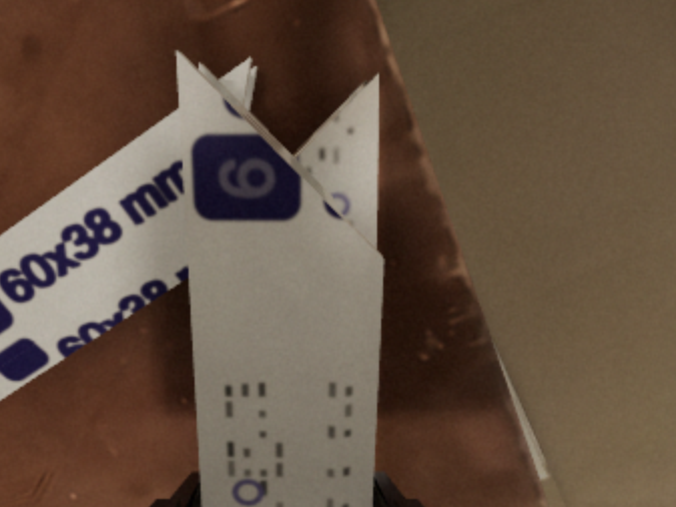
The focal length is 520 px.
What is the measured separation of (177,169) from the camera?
19.5 cm

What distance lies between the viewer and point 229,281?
145mm

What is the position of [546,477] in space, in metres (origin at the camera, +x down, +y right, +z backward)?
(0.517, 0.476, -1.243)

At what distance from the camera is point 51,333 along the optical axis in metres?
0.207

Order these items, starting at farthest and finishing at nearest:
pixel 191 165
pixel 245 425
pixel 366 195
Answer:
pixel 366 195 → pixel 245 425 → pixel 191 165

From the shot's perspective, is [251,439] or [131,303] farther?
[131,303]

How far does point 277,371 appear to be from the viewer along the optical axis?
15.3cm

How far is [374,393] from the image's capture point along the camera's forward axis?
0.525 ft

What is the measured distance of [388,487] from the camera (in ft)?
0.567

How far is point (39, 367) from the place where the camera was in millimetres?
212

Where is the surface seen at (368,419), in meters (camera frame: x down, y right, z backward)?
(0.051, 0.009, -0.162)

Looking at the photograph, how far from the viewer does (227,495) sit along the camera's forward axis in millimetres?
163

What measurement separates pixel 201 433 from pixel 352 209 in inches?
3.89

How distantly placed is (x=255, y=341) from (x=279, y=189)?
0.147 ft

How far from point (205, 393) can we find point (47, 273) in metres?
0.096

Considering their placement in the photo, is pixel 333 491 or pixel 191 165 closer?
pixel 191 165
